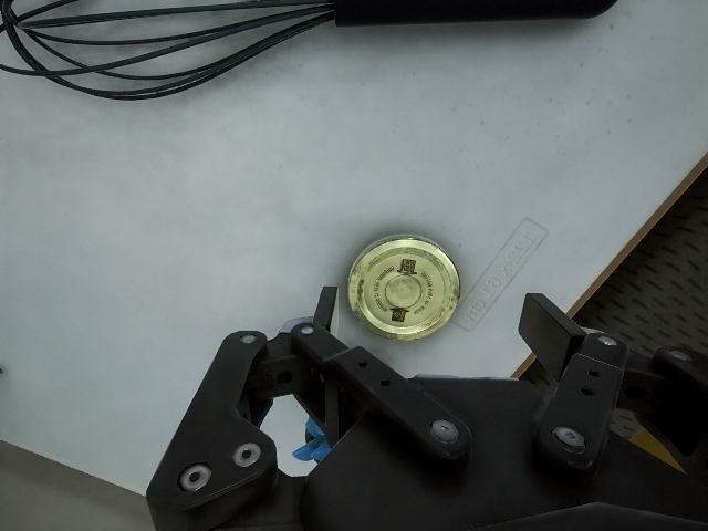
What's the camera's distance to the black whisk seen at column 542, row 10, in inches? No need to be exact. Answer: 6 inches.
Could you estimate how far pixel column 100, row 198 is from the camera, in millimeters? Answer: 194 millimeters.
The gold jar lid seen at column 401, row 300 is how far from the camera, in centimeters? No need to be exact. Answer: 20 centimeters.
